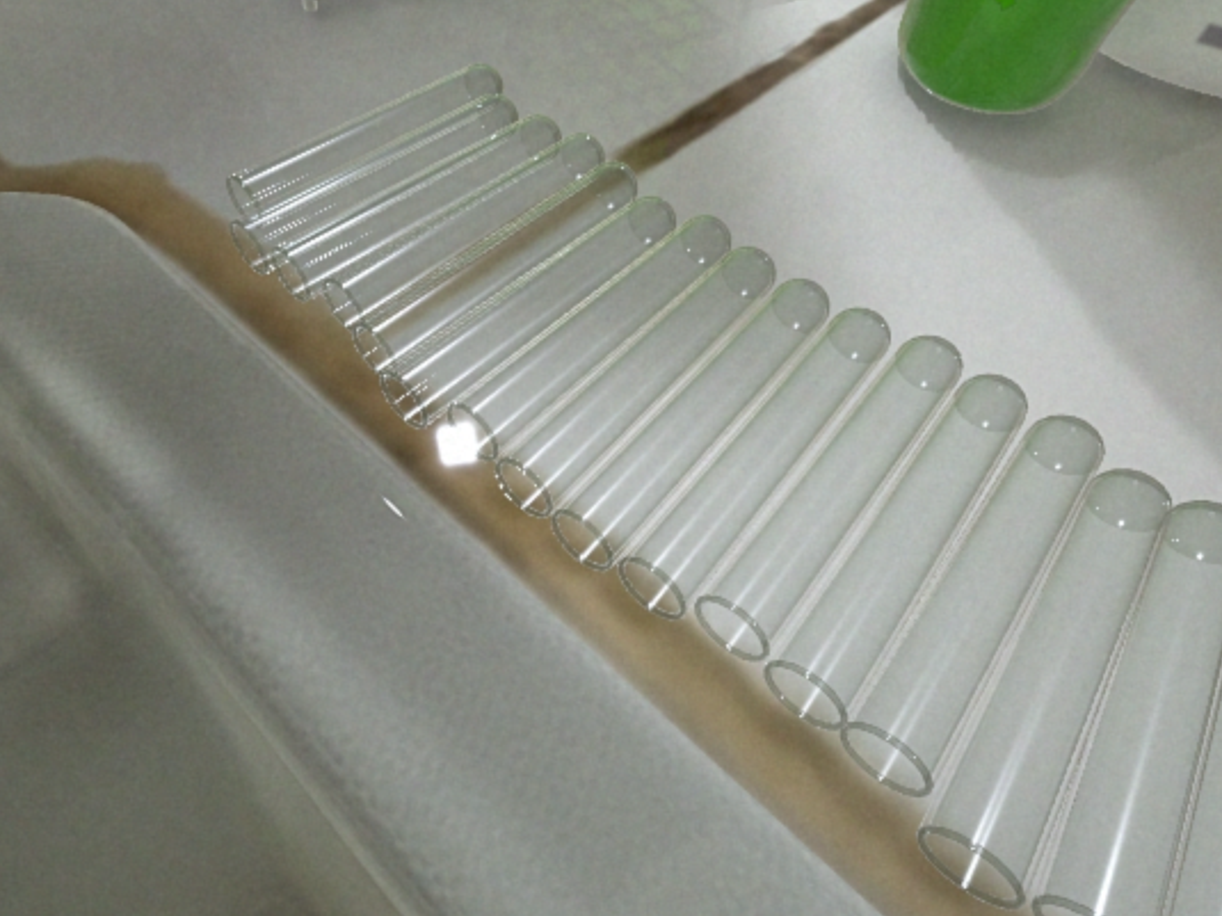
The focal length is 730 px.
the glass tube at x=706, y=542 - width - 0.01 m
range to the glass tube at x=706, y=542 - 0.10 m
